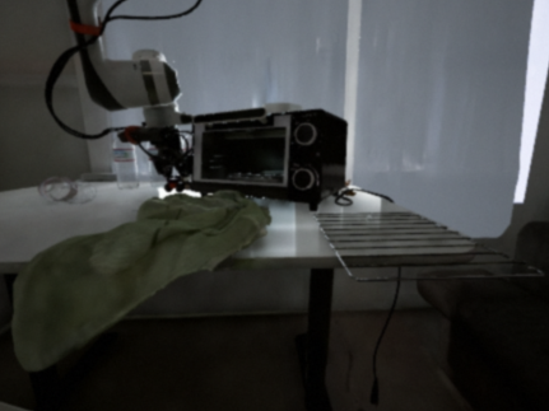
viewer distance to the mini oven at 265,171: 53 cm.
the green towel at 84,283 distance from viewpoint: 26 cm.
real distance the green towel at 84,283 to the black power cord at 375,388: 82 cm.
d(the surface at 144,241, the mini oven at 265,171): 31 cm.
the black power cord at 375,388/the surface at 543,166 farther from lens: The surface at 543,166.
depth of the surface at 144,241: 28 cm.
